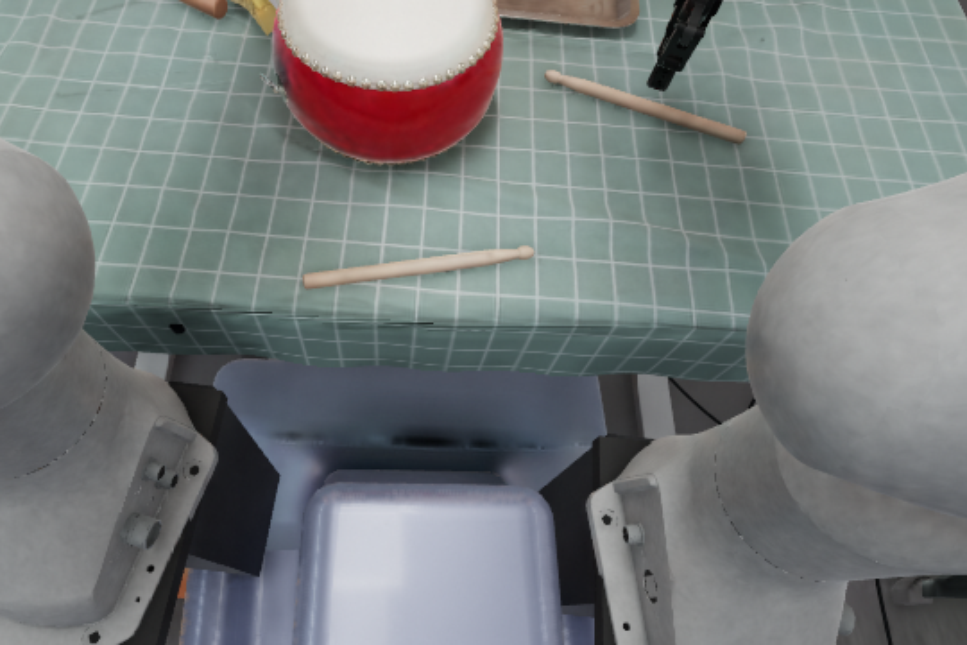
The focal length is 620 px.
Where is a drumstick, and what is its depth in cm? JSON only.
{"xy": [593, 90], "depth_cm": 72.0}
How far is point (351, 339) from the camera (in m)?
0.64
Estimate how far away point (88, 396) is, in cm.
37.4
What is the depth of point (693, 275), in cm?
62.5
